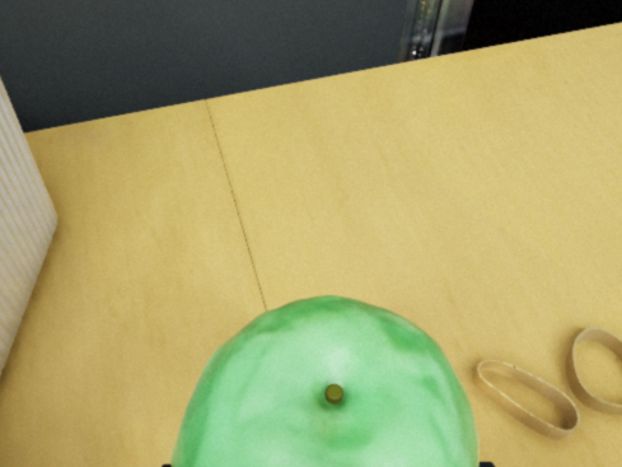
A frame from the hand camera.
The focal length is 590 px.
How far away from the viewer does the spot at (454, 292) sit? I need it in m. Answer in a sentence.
The spot at (454, 292) lies at roughly 0.35 m from the camera.
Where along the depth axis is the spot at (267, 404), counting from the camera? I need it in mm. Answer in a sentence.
The z-distance from the camera to the spot at (267, 404) is 127 mm.
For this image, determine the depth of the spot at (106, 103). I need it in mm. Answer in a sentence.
The spot at (106, 103) appears at a camera distance of 480 mm.
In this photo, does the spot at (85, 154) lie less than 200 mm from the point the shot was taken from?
no
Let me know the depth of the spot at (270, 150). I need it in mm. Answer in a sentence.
Measured from the camera, the spot at (270, 150) is 416 mm away.
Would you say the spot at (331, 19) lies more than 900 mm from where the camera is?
no
